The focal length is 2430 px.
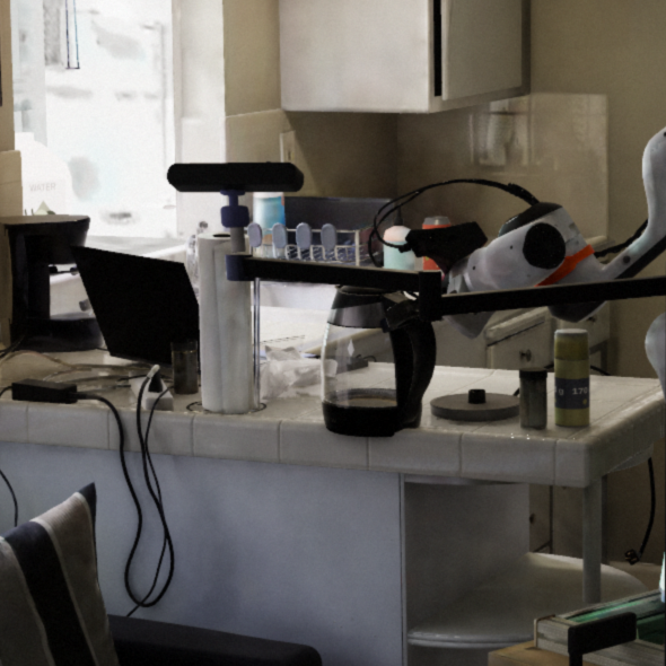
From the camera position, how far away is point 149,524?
3972 mm

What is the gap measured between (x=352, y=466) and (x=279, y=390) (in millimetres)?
319

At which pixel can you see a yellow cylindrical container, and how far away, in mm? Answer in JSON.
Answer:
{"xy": [572, 390], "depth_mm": 3750}

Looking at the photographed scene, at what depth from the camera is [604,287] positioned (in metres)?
2.96

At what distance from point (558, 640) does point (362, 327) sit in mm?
671

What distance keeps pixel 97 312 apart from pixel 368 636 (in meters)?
0.91

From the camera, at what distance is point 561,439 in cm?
365.1

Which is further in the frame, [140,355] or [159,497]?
[140,355]

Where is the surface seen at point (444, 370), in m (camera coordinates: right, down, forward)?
(0.197, 0.067, 4.288)

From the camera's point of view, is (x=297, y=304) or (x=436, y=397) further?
(x=297, y=304)

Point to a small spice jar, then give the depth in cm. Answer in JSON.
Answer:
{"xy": [529, 400], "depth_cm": 374.0}

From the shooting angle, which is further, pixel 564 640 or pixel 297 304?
pixel 297 304

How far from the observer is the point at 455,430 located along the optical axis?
12.339 feet

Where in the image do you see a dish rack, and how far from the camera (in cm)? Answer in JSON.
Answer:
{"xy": [281, 237], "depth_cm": 538.9}

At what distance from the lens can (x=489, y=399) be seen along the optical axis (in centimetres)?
391.4

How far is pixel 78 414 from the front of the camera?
156.77 inches

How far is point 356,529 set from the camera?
3.81 meters

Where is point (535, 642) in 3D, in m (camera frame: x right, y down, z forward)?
(0.274, 0.419, 3.284)

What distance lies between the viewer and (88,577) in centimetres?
371.3

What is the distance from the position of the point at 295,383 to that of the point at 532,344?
1.61 meters
